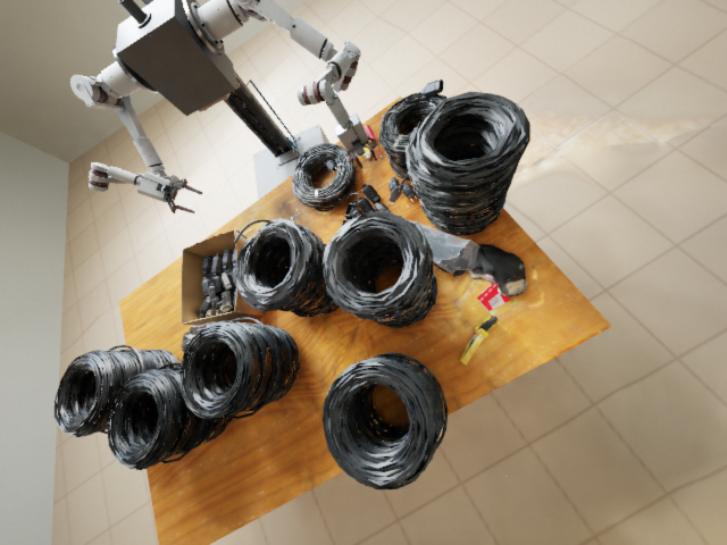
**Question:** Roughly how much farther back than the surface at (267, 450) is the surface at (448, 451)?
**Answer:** 1.6 ft

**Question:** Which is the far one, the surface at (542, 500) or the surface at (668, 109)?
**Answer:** The surface at (668, 109)

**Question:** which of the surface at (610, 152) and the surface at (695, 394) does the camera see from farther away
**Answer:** The surface at (610, 152)

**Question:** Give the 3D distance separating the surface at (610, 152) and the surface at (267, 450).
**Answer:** 8.0 ft

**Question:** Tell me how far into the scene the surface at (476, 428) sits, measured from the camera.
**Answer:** 4.8 ft

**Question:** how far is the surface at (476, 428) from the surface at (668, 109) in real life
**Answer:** 7.3 ft

